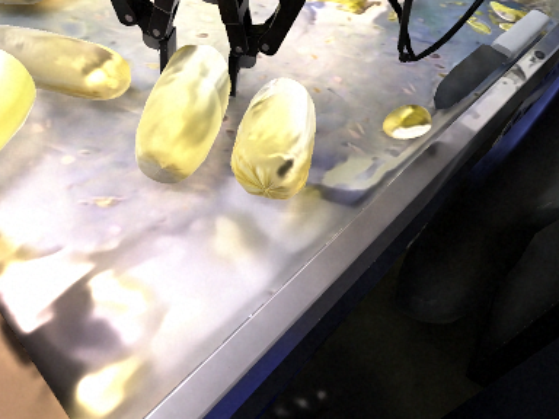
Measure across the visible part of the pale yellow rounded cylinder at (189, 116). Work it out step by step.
Physical size ≈ 5.0 cm
Edges: (148, 96), (218, 131)
Apparent size = sqrt((218 - 148)^2 + (131 - 96)^2) = 78 px
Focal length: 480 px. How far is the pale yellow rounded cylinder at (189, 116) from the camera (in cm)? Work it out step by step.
Depth = focal length * physical size / apparent size = 480 * 5.0 / 78 = 30.8 cm
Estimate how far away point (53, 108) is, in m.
0.34
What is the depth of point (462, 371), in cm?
114.3
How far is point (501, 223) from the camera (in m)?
0.88
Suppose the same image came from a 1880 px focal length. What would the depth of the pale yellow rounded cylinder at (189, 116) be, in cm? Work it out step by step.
Depth = focal length * physical size / apparent size = 1880 * 5.0 / 78 = 120.5 cm
